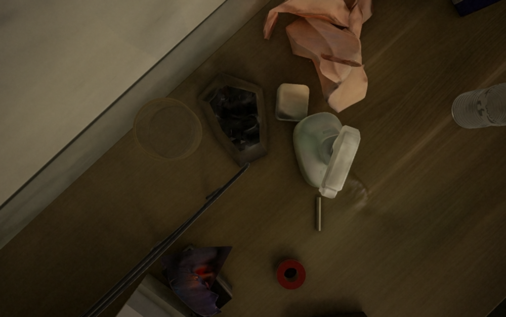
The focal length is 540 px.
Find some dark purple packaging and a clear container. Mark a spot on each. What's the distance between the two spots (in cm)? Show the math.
Dark purple packaging: pixel (193, 277), depth ≈ 83.5 cm
Clear container: pixel (155, 127), depth ≈ 91.1 cm
Offset in the image plane ≈ 24.6 cm
Depth offset = 91.1 − 83.5 = 7.6 cm
Distance = √(offset in the image plane² + depth offset²) = √(24.6² + 7.6²) = 25.7 cm
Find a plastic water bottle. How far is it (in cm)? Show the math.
Location: (474, 114)
Opposite edges: (478, 89), (481, 127)
Size in the image = √((481 − 478)² + (127 − 89)²) = 38 px
True size ≈ 6.0 cm
Depth = focal length × true size ÷ size in the image = 540 × 6.0 ÷ 38 = 85.3 cm
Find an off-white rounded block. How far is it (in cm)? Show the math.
Location: (291, 98)
Opposite edges: (290, 120), (293, 84)
Size in the image = √((293 − 290)² + (120 − 84)²) = 36 px
True size ≈ 5.8 cm
Depth = focal length × true size ÷ size in the image = 540 × 5.8 ÷ 36 = 87.0 cm
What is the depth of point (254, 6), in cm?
85.0
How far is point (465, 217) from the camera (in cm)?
93.2
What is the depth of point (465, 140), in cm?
93.0
